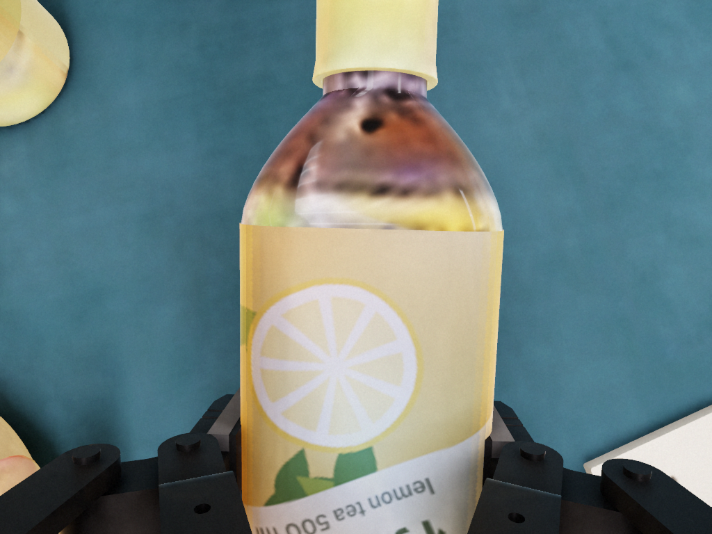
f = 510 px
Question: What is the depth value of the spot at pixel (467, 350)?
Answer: Roughly 4.2 in.

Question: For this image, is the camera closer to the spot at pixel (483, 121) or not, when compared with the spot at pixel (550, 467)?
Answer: No.

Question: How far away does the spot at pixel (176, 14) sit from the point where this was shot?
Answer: Roughly 8.7 in.

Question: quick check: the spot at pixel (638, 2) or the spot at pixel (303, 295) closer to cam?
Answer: The spot at pixel (303, 295).

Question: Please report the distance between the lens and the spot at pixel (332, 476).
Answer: Roughly 4.3 in.

